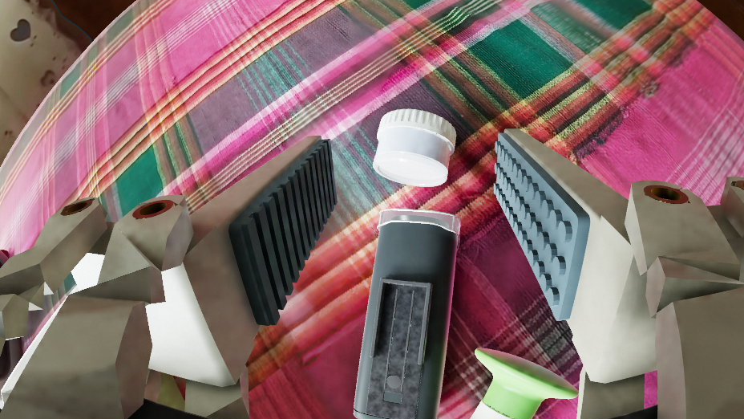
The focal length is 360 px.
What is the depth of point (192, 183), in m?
0.158
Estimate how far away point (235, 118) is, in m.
0.169
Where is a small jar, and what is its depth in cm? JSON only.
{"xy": [406, 164], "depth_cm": 11.9}
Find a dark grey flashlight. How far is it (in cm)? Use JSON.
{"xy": [414, 235], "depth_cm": 11.0}
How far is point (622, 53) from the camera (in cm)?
14.9
